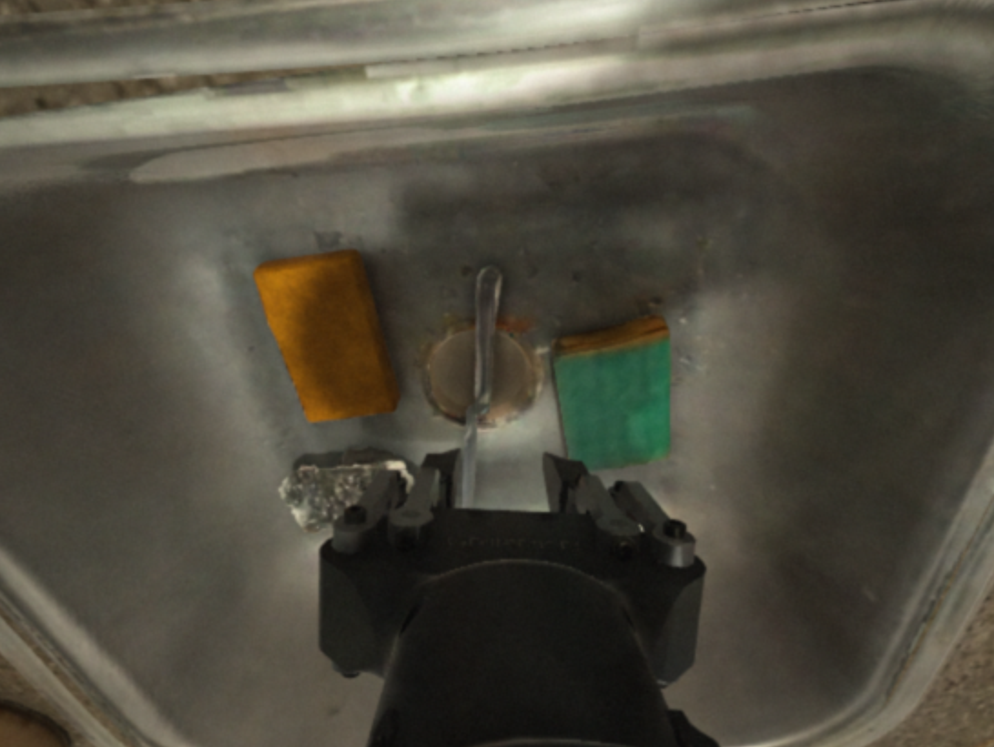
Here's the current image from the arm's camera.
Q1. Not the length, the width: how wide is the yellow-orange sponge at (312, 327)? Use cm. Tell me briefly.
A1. The yellow-orange sponge at (312, 327) measures 6.6 centimetres across.

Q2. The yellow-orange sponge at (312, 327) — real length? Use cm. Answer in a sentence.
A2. A ruler laid along the yellow-orange sponge at (312, 327) would read about 11.1 centimetres.

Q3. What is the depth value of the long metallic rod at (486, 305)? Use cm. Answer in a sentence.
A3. Seen from the camera, the long metallic rod at (486, 305) lies at a depth of 30.3 centimetres.

